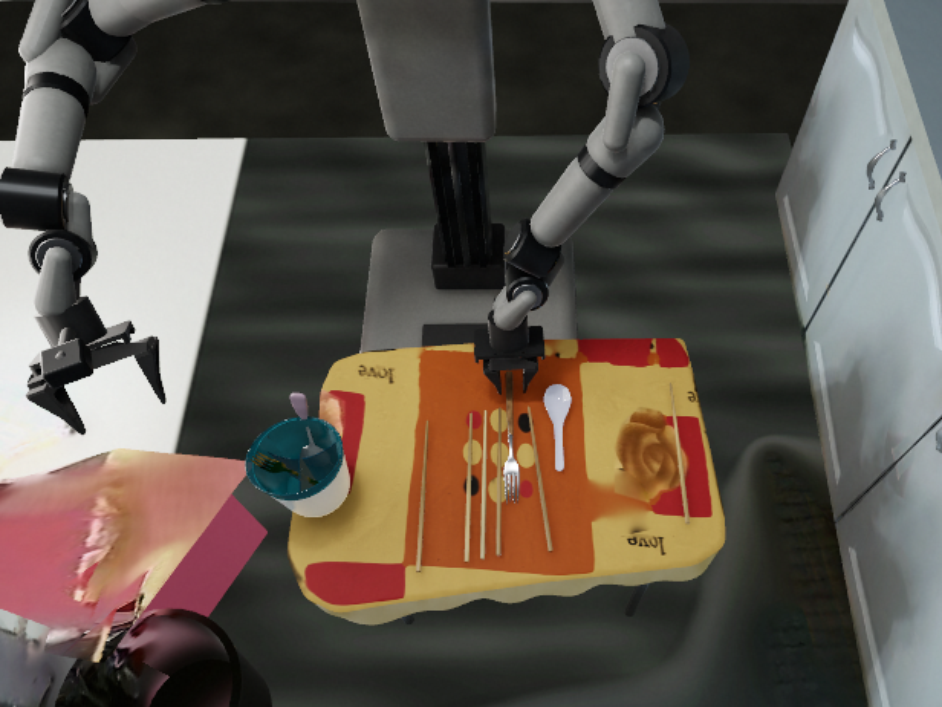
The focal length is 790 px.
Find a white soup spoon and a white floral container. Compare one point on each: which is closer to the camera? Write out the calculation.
White soup spoon: pixel (563, 398), depth ≈ 122.9 cm
White floral container: pixel (274, 441), depth ≈ 107.7 cm
Comparison: 107.7 < 122.9
Closer to the camera: white floral container
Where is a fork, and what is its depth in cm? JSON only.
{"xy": [509, 469], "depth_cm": 117.1}
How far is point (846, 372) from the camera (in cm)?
157.9
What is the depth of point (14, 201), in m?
0.811
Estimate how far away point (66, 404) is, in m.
0.921
